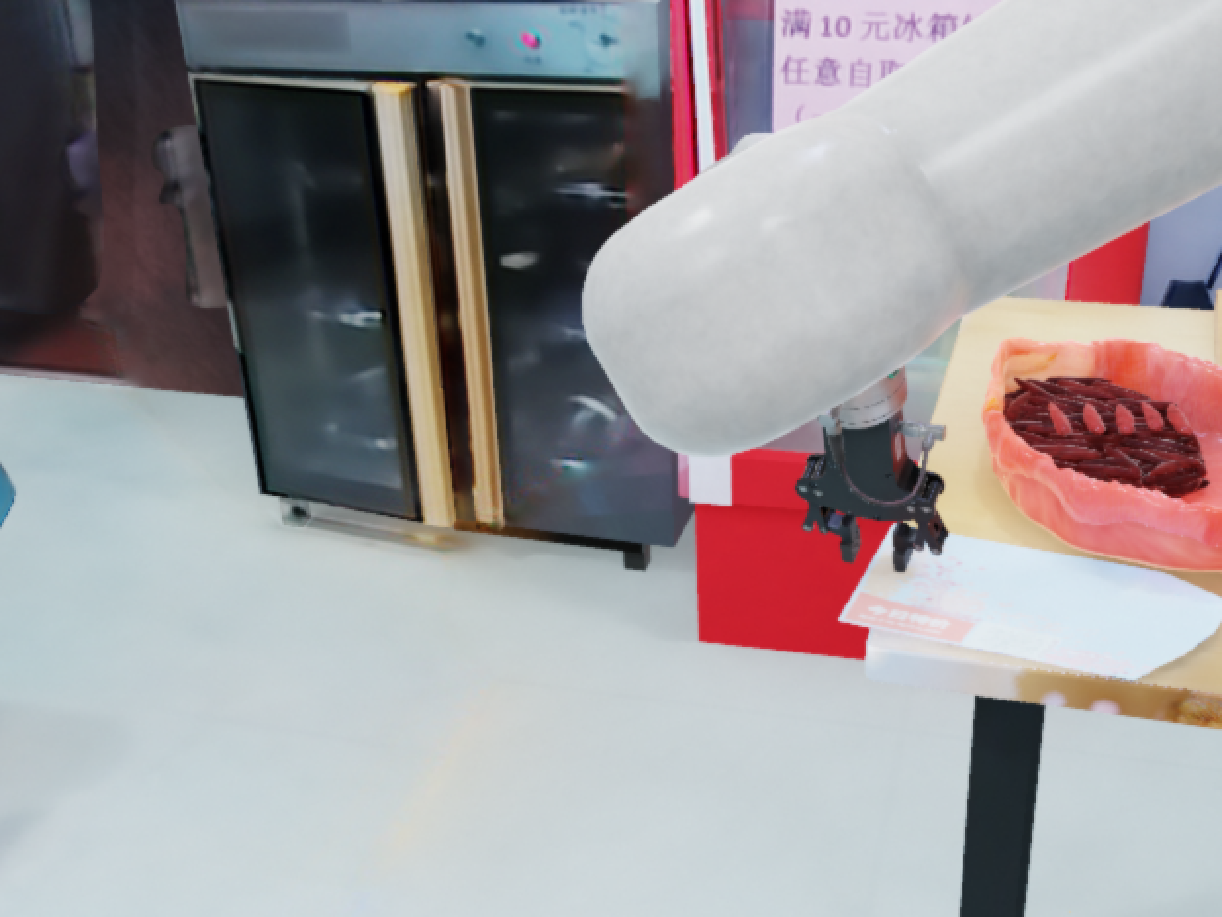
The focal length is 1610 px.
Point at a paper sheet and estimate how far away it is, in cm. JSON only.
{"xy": [1085, 618], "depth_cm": 100.6}
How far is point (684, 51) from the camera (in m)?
1.925
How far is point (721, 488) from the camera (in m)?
2.180
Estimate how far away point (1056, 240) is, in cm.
53.5
